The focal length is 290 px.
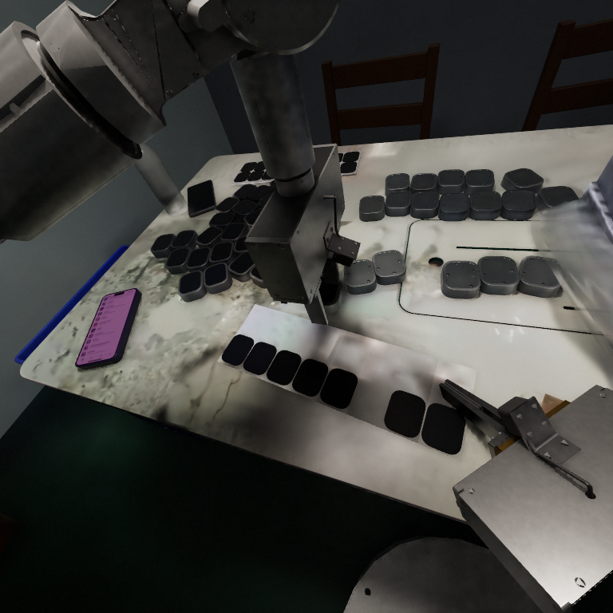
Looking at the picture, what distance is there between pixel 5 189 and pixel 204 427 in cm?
33.4

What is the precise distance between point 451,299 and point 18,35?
480 mm

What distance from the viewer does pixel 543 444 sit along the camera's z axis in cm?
23.3

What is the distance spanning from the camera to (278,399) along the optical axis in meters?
0.40

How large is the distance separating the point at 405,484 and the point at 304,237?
28.1 centimetres

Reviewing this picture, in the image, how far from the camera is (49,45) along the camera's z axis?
0.436ft

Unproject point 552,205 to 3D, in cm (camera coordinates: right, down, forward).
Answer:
(41.3, -16.9, 48.1)

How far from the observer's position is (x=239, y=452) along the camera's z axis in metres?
1.08

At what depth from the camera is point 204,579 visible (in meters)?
0.88

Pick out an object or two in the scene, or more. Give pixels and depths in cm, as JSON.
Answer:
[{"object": "white sheet", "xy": [402, 369], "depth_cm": 38.4}, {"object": "phone", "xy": [113, 338], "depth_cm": 51.3}, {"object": "dark grey block", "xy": [482, 201], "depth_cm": 52.4}]

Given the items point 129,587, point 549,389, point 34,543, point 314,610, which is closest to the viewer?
point 549,389

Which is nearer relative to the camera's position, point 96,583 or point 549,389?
point 549,389

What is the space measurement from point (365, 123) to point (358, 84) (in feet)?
0.44

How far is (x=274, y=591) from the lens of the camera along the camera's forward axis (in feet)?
2.72

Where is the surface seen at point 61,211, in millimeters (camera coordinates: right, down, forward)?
(-153, -59, 179)

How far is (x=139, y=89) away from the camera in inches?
6.34

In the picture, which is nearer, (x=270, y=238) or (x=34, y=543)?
(x=270, y=238)

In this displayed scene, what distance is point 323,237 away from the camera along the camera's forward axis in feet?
1.01
